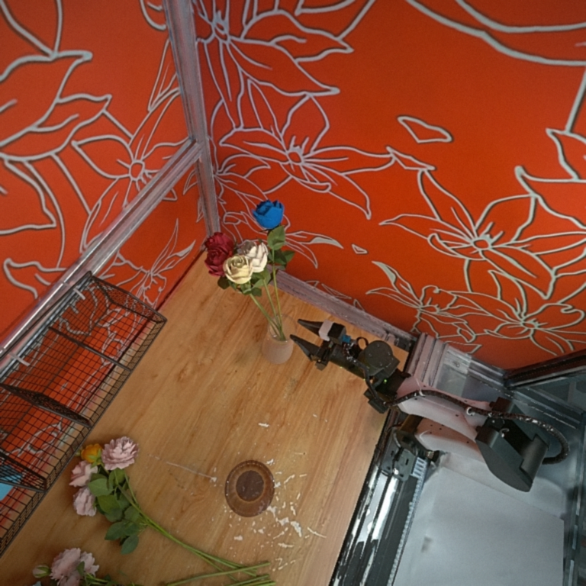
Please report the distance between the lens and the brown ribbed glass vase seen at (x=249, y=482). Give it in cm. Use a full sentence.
Along the camera's viewing axis, the brown ribbed glass vase seen at (x=249, y=482) is 86.2 centimeters out.

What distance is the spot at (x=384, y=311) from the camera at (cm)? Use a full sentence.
The estimated depth of the spot at (x=384, y=311) from the camera is 109.4 centimeters.

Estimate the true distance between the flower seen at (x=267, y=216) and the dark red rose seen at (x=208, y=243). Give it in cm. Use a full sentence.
The distance from the flower seen at (x=267, y=216) to the dark red rose seen at (x=208, y=243) is 11.9 centimeters.

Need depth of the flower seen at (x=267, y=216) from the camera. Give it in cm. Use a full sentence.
In this image, the depth of the flower seen at (x=267, y=216) is roughly 63.2 centimeters.

